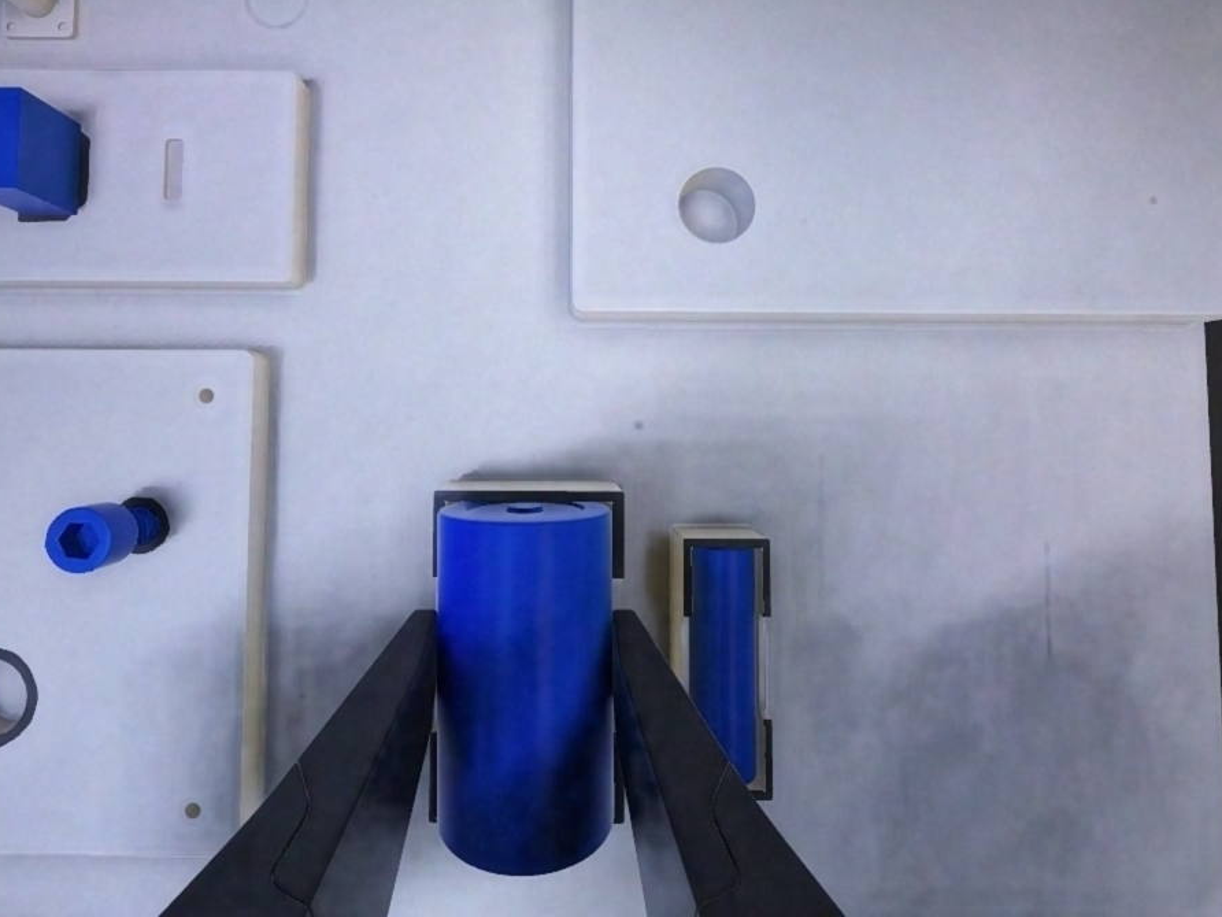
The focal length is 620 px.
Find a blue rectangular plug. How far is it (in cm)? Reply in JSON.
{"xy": [3, 158], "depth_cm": 12.5}
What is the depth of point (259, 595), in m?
0.143
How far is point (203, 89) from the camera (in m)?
0.143
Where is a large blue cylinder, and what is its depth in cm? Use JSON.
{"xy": [513, 627], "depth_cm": 10.3}
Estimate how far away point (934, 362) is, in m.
0.149
